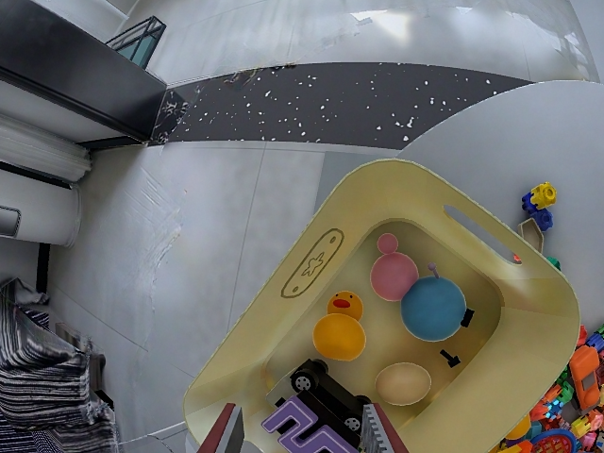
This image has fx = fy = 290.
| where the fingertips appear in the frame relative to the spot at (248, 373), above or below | Below |
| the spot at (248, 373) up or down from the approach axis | Down |
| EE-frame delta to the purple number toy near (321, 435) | Right by 1.3 centimetres, down by 5.7 centimetres, forward by 6.2 centimetres |
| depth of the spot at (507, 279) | 16.2 centimetres |
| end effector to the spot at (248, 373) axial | 12.9 centimetres |
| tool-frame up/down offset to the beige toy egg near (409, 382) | Down by 2.5 centimetres |
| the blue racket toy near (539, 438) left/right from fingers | Right by 20.2 centimetres |
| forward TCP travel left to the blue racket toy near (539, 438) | 3.5 centimetres |
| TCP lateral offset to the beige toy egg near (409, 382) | Right by 7.8 centimetres |
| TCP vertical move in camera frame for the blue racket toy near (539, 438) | Down |
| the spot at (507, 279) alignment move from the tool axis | Right by 14.3 centimetres, up by 5.2 centimetres |
